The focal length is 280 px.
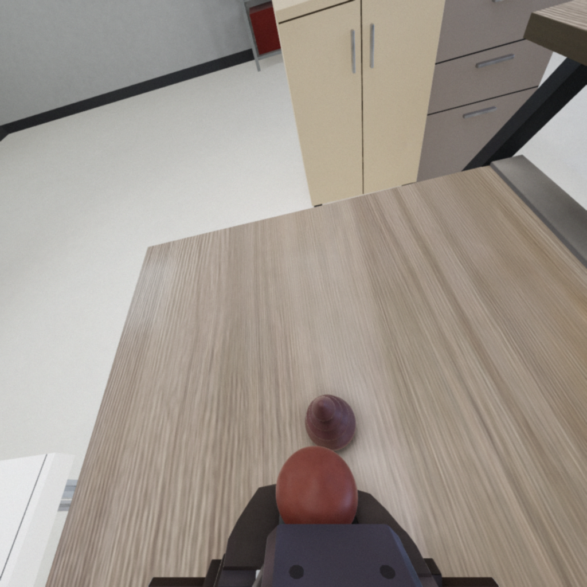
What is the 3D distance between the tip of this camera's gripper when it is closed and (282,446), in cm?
7.5

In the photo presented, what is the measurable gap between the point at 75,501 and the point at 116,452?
3.7 centimetres

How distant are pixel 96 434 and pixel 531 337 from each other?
34.0 centimetres

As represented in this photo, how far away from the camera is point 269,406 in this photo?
210mm

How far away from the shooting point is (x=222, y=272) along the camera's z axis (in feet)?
0.994

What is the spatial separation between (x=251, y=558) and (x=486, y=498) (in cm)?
14.7

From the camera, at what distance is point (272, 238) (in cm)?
31.7

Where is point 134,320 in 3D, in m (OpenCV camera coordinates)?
(-0.164, 0.027, 0.289)

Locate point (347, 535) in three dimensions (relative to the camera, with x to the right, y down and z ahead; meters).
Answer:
(0.011, 0.051, 0.059)

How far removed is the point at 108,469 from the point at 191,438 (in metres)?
0.065

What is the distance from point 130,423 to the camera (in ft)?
0.741

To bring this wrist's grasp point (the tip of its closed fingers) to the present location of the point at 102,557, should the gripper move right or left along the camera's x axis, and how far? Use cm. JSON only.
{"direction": "left", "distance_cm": 12.9}

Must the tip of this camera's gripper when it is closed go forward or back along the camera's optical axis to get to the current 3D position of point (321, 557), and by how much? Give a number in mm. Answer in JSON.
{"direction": "back", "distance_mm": 67}

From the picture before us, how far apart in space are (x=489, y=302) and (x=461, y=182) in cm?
15.6

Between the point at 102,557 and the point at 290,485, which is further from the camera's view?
the point at 102,557

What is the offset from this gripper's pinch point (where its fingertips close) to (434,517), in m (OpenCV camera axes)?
(0.070, 0.031, 0.036)

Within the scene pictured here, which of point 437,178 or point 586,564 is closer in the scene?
point 586,564

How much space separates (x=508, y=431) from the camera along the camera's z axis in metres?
0.172

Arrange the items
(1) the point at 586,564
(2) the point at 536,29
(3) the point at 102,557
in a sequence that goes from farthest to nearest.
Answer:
1. (2) the point at 536,29
2. (3) the point at 102,557
3. (1) the point at 586,564

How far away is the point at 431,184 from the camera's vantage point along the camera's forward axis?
0.314 m

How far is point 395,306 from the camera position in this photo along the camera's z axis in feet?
0.774

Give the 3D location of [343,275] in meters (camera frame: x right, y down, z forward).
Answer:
(0.048, -0.017, 0.266)

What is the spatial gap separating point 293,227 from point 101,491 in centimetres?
28.4

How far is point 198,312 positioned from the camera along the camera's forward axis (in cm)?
27.8

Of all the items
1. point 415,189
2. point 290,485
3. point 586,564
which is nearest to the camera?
point 290,485

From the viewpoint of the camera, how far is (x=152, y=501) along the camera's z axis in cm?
19.0
